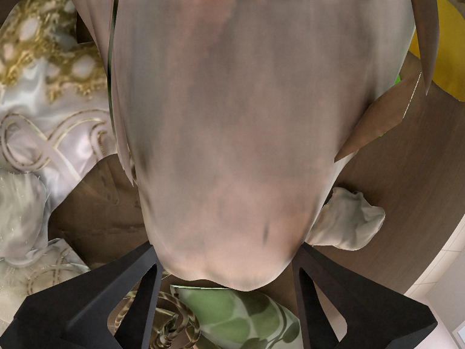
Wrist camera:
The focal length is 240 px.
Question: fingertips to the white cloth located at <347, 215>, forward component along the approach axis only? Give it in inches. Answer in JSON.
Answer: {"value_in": 3.2}

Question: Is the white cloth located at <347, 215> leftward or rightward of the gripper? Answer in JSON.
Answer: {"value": "right"}

